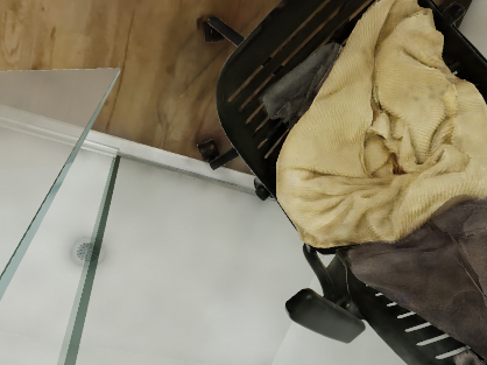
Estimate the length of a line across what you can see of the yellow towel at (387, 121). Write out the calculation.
Physical size ≈ 39.9 cm
Edges: (276, 187), (461, 79)
Apparent size = sqrt((461 - 276)^2 + (187 - 79)^2) = 214 px
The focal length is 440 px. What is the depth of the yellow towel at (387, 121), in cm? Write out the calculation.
Depth = focal length * physical size / apparent size = 440 * 39.9 / 214 = 82.0 cm
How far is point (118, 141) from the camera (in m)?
1.242
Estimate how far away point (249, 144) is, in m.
0.797
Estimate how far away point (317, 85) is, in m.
0.783
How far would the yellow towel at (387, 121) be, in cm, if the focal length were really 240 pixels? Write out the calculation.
Depth = focal length * physical size / apparent size = 240 * 39.9 / 214 = 44.7 cm
